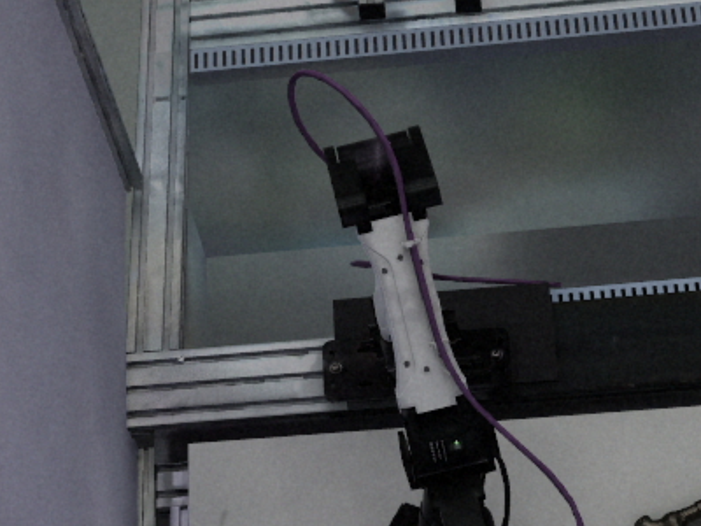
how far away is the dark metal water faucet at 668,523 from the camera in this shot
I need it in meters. 2.02 m
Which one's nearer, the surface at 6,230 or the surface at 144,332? the surface at 6,230
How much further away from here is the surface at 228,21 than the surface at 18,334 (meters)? 0.75 m
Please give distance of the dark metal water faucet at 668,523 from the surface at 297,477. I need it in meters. 0.39 m
